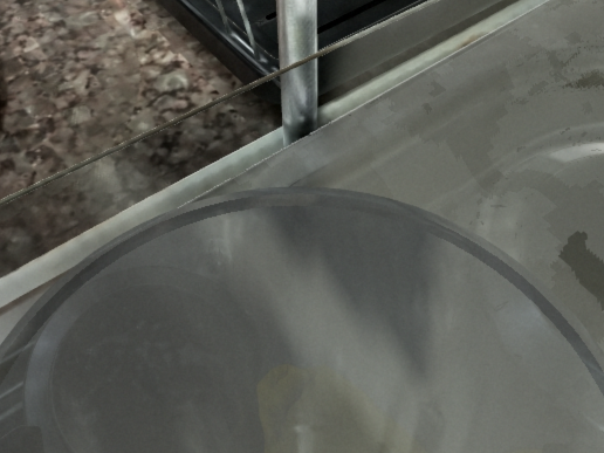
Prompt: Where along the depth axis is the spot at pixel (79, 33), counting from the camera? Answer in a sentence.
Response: It's about 40.8 cm away.

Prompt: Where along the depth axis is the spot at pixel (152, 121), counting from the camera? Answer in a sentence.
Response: It's about 37.0 cm away.

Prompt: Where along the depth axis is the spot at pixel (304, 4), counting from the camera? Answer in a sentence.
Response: It's about 26.4 cm away.

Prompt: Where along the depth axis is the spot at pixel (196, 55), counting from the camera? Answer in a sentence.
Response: It's about 39.9 cm away.

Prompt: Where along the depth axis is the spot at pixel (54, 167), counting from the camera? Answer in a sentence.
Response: It's about 35.1 cm away.

